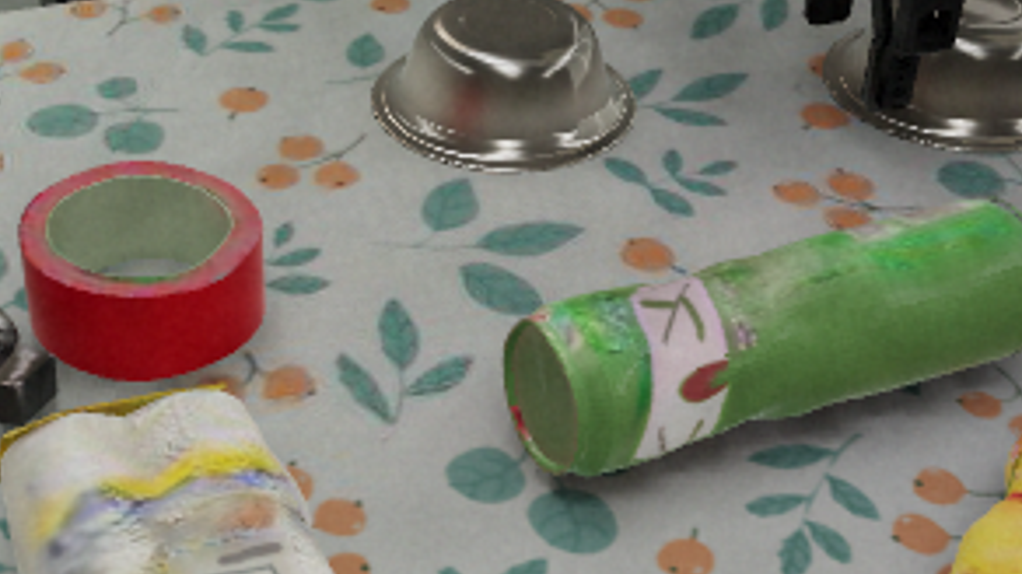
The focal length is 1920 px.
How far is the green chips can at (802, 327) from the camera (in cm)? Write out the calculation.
Real size ≈ 6.3 cm
Edge pixels: (782, 245), (822, 405)
Size in pixels = √((822 - 782)² + (405 - 245)²) = 165 px
Depth = focal length · real size / size in pixels = 1920 · 6.3 / 165 = 73.3 cm
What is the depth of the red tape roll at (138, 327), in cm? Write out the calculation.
Real size ≈ 9.7 cm
Edge pixels: (25, 278), (261, 262)
Size in pixels = √((261 - 25)² + (278 - 262)²) = 237 px
Depth = focal length · real size / size in pixels = 1920 · 9.7 / 237 = 78.6 cm
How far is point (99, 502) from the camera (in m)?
0.663
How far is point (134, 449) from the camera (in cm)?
69.5
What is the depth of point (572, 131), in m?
0.915
